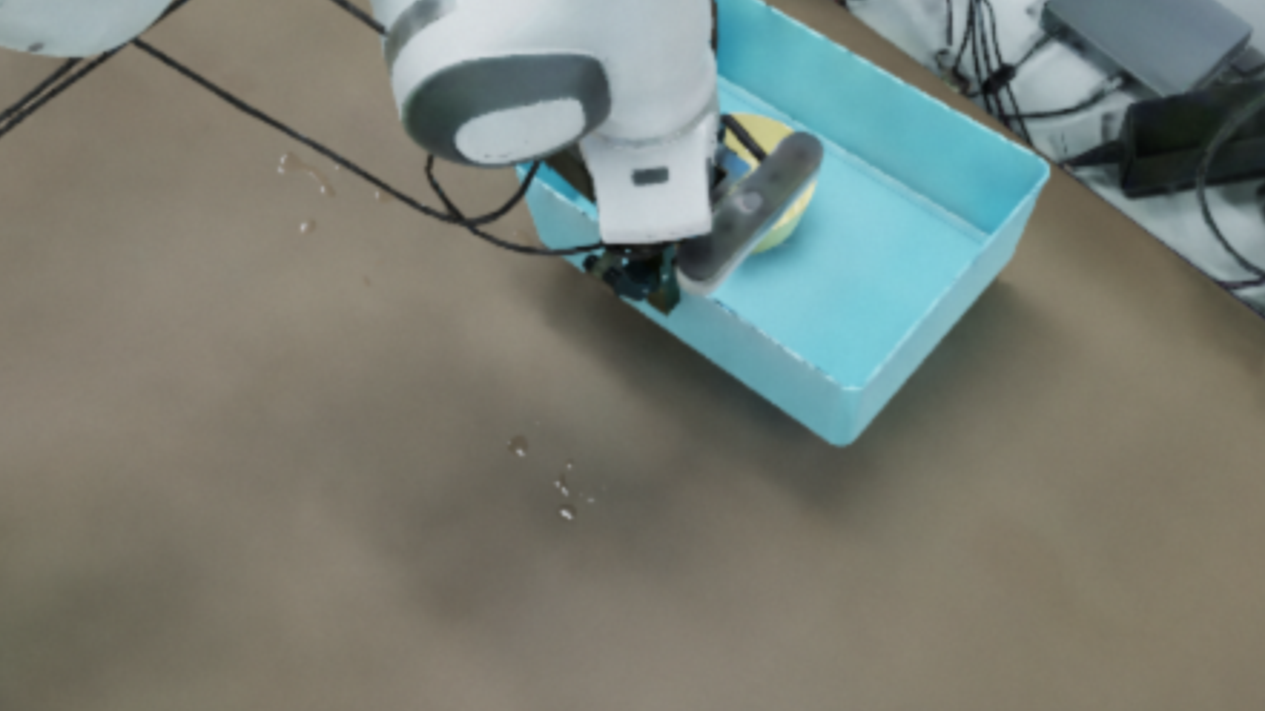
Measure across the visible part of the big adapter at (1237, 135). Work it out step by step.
True span ≈ 7.3 cm
Opposite edges: (1228, 83), (1243, 168)
Apparent span = √((1243 − 1228)² + (168 − 83)²) = 86 px
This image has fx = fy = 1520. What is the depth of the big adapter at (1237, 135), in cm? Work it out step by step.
Distance from the camera = focal length × true span / apparent span = 1520 × 7.3 / 86 = 129.0 cm
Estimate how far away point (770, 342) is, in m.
1.027
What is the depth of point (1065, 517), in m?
1.097
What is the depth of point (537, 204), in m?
1.152
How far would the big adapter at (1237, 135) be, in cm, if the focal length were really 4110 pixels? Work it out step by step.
Distance from the camera = focal length × true span / apparent span = 4110 × 7.3 / 86 = 348.9 cm
